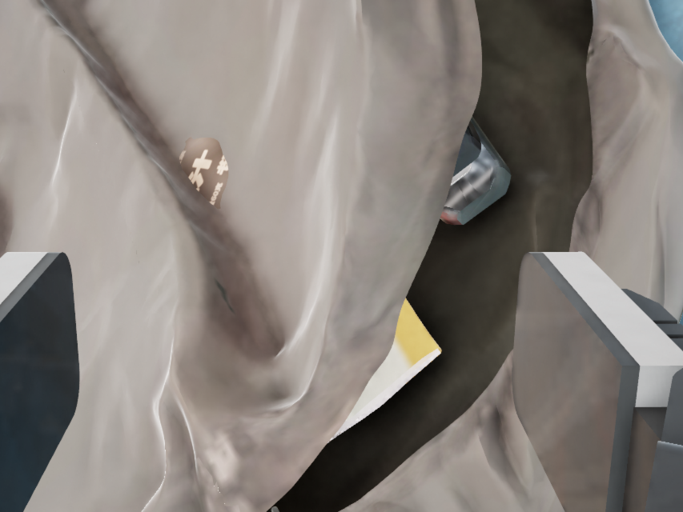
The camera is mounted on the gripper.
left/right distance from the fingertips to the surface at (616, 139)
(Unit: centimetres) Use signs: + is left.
-9.4
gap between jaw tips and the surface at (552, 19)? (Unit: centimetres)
25.6
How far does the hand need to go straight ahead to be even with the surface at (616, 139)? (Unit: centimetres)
16.5
